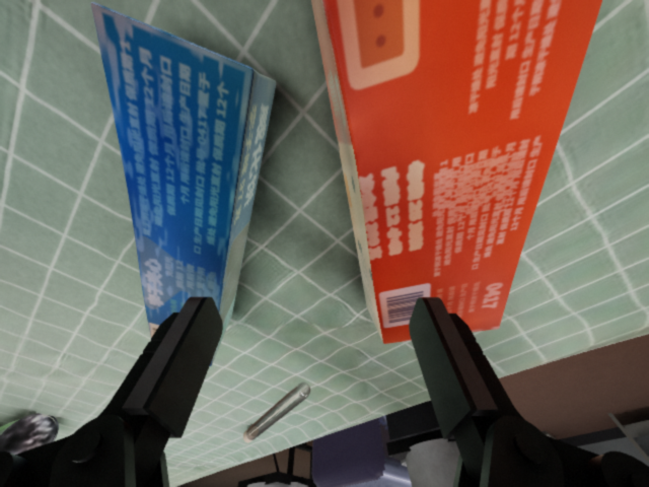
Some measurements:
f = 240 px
Work out how much farther the point at x=608, y=99 lies from the camera than the point at x=481, y=106 does. (in millimeters) roughly 36 mm
Do you think the point at x=162, y=407 or the blue cookie box at x=182, y=191 is closer to the camera? the point at x=162, y=407
From where this photo was taken, how far away is the point at x=356, y=332? (in millimeters) roughly 248 mm
The point at x=589, y=95 — depth? (in millimeters) roughly 127 mm
Give me the depth of the point at x=305, y=486. (in millimeters) roughly 627 mm
What's the camera depth reading for the point at x=172, y=399? (in millimeters) roughly 66 mm
How far apart, point to point, are the point at x=305, y=486 and the blue cookie box at x=182, y=191? (in millimeters) roughly 845 mm
